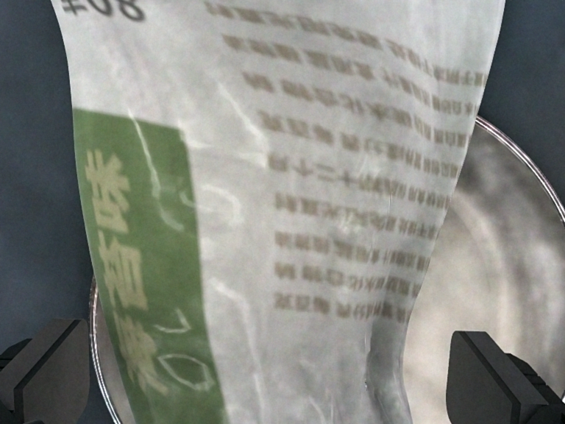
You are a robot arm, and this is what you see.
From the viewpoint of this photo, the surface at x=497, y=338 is 180 mm away.
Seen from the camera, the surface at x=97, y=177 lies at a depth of 126 mm.
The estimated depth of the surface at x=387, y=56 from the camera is 126 mm.
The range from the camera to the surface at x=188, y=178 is 119 mm.
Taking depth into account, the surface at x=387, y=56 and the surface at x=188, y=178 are 48 mm apart.
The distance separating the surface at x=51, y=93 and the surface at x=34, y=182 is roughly 25 mm.
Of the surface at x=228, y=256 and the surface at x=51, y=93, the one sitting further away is the surface at x=51, y=93.
